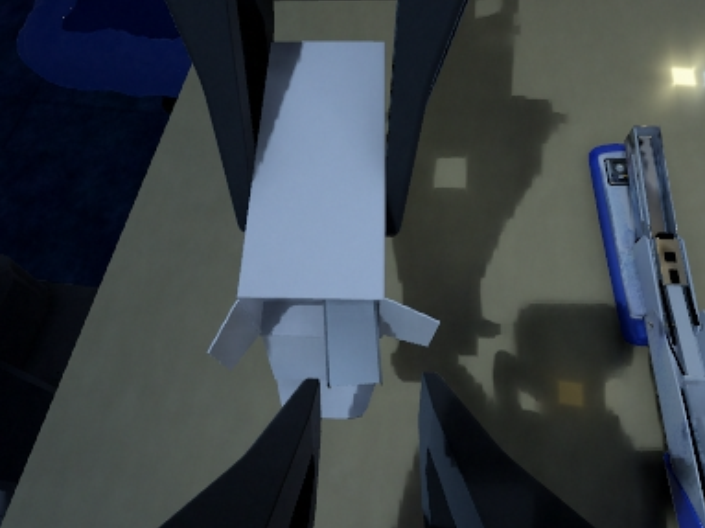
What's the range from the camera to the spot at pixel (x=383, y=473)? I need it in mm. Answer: 244 millimeters
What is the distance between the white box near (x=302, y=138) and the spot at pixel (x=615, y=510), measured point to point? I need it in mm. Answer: 217 millimeters
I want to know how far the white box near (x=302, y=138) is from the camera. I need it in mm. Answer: 127 millimeters
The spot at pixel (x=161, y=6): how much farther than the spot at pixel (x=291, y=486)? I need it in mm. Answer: 773 millimeters
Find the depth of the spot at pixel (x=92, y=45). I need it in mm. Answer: 795 millimeters
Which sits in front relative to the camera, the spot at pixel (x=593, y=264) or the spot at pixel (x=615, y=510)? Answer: the spot at pixel (x=615, y=510)
